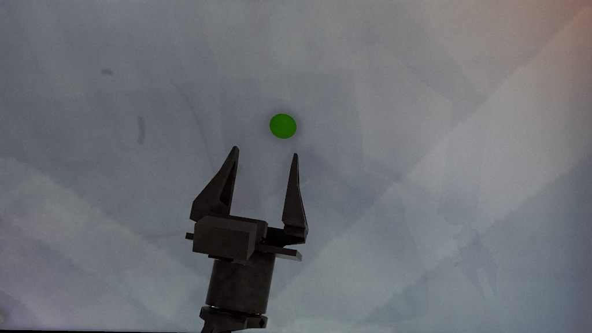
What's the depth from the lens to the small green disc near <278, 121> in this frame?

It's about 0.474 m away.

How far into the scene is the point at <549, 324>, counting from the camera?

0.574 m, roughly.

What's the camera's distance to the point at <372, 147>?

Close to 0.480 m.

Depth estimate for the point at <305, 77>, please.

The depth is 0.451 m.

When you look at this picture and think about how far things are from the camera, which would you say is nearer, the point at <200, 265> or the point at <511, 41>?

Closer: the point at <511, 41>

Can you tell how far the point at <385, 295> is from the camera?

It's roughly 0.599 m from the lens.

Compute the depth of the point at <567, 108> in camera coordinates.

I'd say 0.421 m.

